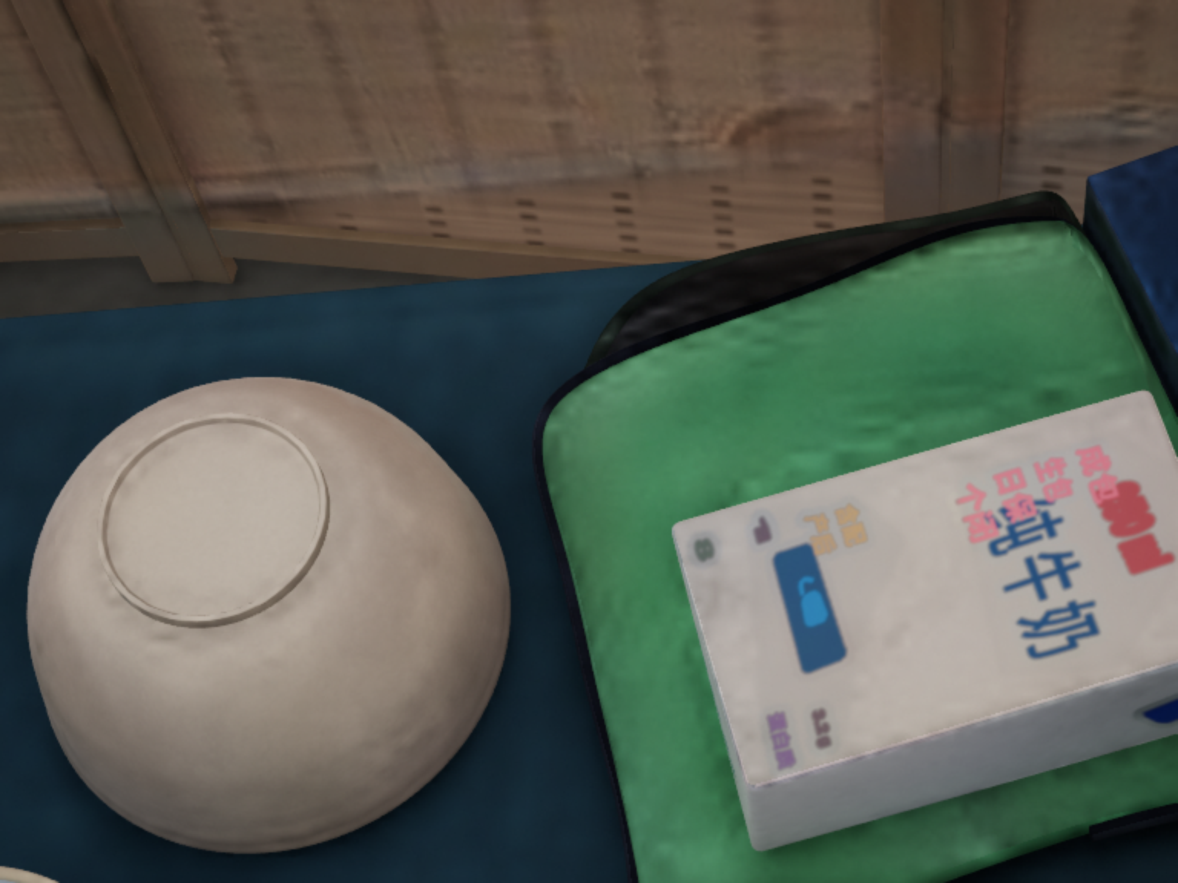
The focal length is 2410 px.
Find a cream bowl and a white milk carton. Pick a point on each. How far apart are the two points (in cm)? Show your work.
Cream bowl: at (233, 670), depth ~ 52.5 cm
White milk carton: at (899, 638), depth ~ 50.8 cm
Difference in the image plane ~ 14.3 cm
Depth difference = 52.5 - 50.8 = 1.7 cm
Distance = sqrt(difference in the image plane**2 + depth difference**2) = sqrt(14.3**2 + 1.7**2) = 14.4 cm
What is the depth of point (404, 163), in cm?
146.0
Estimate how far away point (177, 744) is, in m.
0.53
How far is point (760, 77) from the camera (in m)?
1.33
